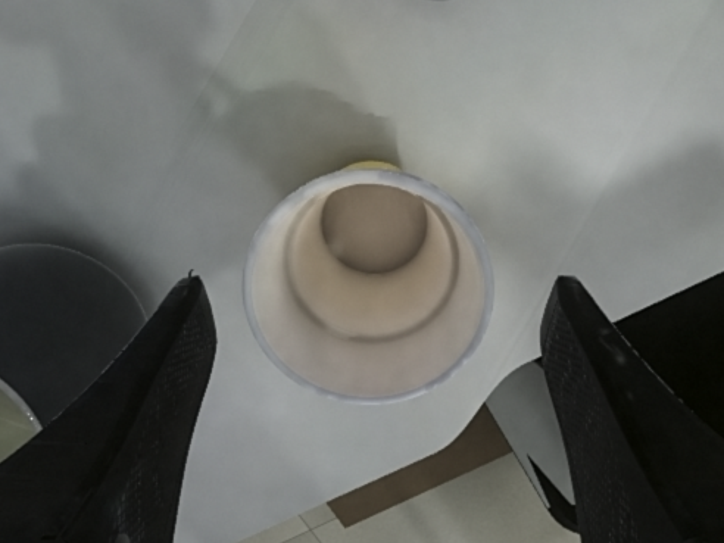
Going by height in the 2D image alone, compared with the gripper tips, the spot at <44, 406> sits lower.
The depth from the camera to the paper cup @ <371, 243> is 25 cm.
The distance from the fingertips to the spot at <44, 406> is 12 cm.
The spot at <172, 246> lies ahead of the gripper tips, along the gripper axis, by 9 cm.
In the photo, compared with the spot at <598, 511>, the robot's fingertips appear higher.
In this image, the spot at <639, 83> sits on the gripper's right.
